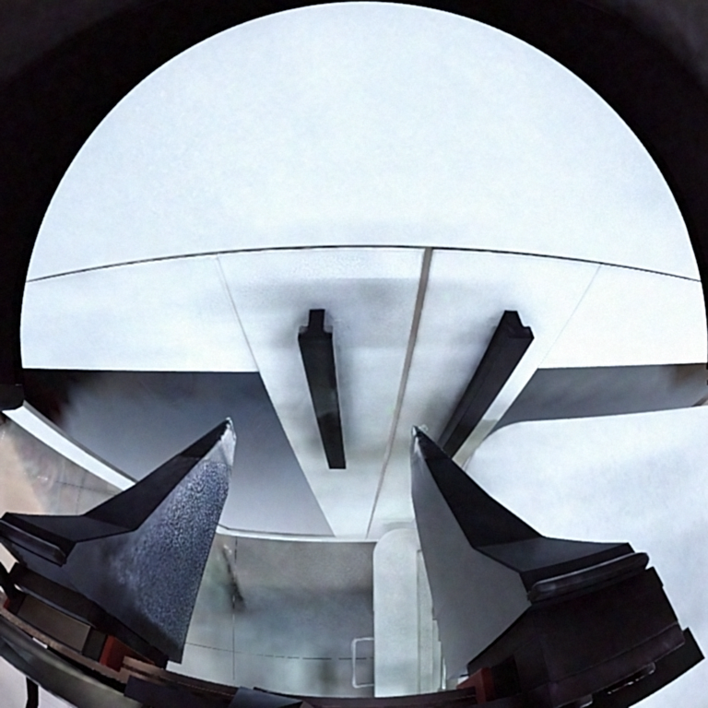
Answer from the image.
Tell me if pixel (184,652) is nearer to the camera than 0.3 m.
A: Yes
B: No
B: No
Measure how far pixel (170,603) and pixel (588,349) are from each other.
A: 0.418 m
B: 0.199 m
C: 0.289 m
B: 0.199 m
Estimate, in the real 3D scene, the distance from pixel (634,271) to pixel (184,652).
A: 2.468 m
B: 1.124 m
B: 1.124 m
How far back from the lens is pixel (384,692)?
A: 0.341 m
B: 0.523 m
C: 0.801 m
A: 0.341 m
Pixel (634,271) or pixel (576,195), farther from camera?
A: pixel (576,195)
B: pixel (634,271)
B: pixel (634,271)
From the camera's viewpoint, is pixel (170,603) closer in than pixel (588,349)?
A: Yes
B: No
A: Yes
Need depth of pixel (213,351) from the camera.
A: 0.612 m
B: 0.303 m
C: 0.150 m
C: 0.150 m
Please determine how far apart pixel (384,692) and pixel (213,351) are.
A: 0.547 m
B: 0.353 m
A: 0.547 m
